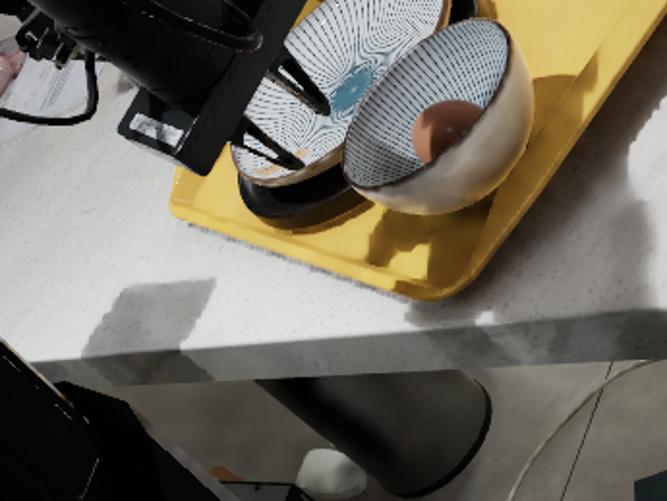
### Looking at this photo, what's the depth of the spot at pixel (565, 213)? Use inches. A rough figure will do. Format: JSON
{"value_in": 30}

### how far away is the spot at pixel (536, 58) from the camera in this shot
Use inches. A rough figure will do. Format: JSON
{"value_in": 34}

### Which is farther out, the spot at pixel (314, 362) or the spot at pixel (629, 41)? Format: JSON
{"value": "spot at pixel (314, 362)"}

